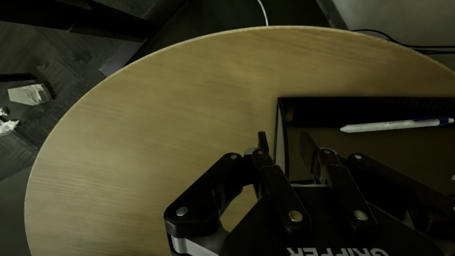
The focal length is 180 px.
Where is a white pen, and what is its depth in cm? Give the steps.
Position in the image: (430, 122)
Edges: (340, 128), (453, 118)
Apparent size = sqrt((453 - 340)^2 + (128 - 118)^2) = 113 px
True size: about 14.4 cm
Distance from the camera = focal length * true size / apparent size = 180 * 14.4 / 113 = 22.9 cm
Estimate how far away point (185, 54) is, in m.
0.211
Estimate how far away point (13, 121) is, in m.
1.015
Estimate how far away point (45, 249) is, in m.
0.321
